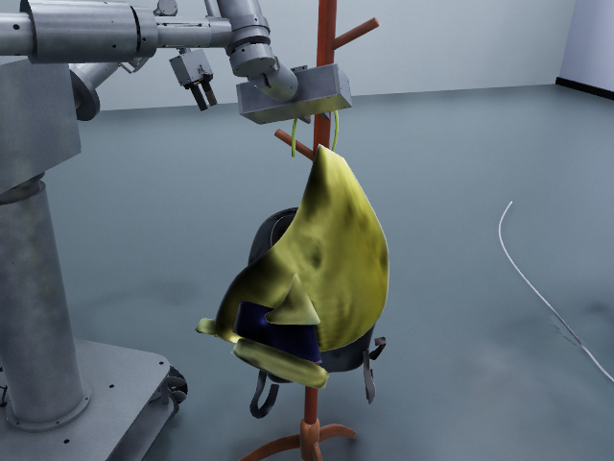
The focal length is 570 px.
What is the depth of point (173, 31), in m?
0.59
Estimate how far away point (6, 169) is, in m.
1.02
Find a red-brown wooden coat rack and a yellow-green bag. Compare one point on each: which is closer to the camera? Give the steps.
Red-brown wooden coat rack: at (300, 440), depth ≈ 144.5 cm
Yellow-green bag: at (294, 300), depth ≈ 105.2 cm
Compare the depths: 105.2 < 144.5
Closer: yellow-green bag
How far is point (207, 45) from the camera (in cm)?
62.9
